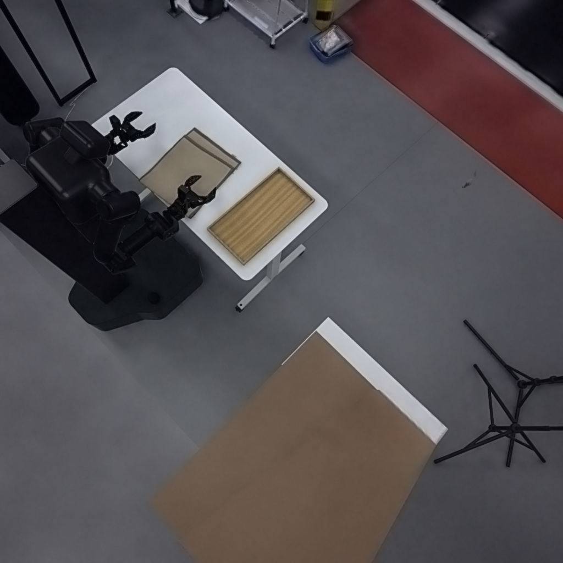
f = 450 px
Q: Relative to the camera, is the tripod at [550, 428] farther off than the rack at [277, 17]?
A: no
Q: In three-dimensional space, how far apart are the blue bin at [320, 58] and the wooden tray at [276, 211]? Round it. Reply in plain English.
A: Best guess: 1.9 metres.
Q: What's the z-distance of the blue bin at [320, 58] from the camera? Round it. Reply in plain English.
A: That's 3.5 metres.
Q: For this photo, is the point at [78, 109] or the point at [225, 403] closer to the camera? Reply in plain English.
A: That would be the point at [225, 403].
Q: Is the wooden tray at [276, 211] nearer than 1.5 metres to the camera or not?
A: no
